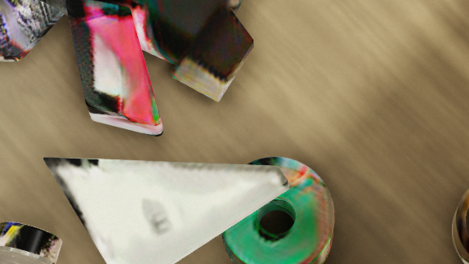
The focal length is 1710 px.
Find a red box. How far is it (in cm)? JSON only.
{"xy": [111, 85], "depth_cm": 87.2}
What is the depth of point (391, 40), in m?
0.90
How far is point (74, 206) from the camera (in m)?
0.83
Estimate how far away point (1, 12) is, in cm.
90.7
